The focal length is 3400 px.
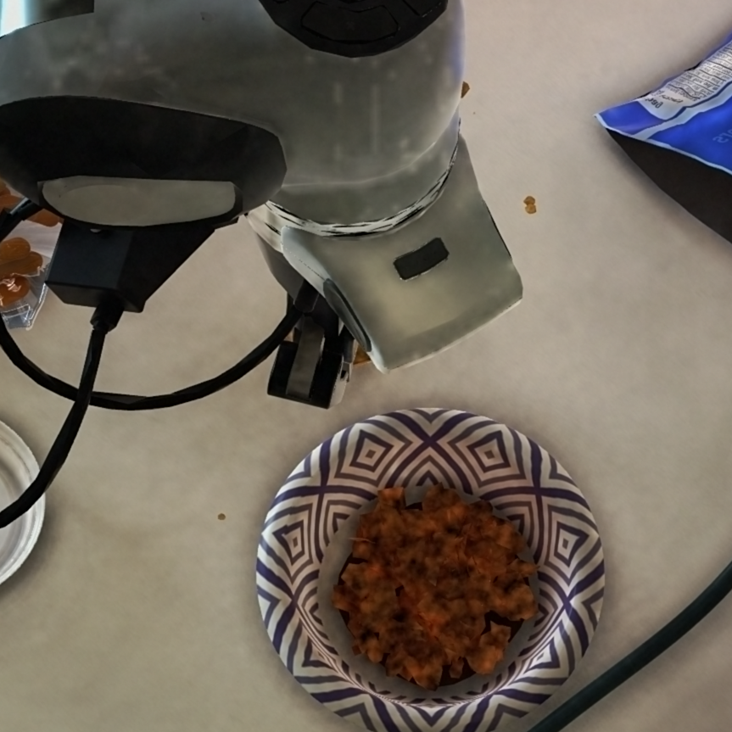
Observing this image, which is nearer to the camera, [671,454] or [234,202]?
[234,202]

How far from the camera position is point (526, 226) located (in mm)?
1542

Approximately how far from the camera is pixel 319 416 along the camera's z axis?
150.9 cm

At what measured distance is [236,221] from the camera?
4.399 feet

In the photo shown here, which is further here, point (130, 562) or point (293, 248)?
point (130, 562)

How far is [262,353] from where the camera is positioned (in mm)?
1334

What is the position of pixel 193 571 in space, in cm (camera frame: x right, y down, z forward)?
(-7.5, 9.0, 148.2)

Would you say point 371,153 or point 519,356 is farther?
point 519,356

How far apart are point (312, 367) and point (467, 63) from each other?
0.238m

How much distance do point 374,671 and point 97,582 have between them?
0.127 meters

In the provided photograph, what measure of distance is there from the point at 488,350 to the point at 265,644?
0.553 ft

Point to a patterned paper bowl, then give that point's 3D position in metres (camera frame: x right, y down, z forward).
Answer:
[455, 548], at (0.039, 0.079, 1.471)

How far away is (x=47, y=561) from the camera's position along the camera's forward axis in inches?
58.39

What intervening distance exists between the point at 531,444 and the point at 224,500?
0.454 ft

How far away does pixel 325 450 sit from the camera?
1.466 metres

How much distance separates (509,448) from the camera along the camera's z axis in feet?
4.814

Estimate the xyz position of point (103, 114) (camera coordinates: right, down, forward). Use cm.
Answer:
(-9.2, -8.8, 118.7)

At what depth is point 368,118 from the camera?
3.912 feet
